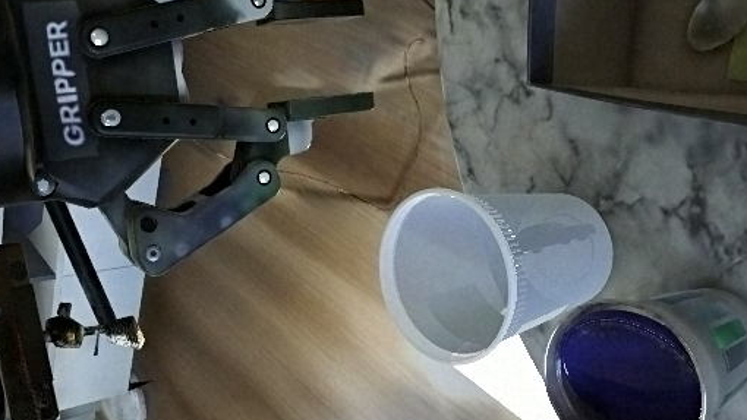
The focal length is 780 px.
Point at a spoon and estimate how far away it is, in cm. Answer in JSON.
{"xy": [716, 10], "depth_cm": 48.7}
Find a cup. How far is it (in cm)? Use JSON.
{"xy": [738, 344], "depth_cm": 45.2}
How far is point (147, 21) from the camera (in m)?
0.252
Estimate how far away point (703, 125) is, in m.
0.506
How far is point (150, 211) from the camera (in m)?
0.263
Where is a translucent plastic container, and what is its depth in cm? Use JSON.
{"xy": [492, 265], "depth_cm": 61.0}
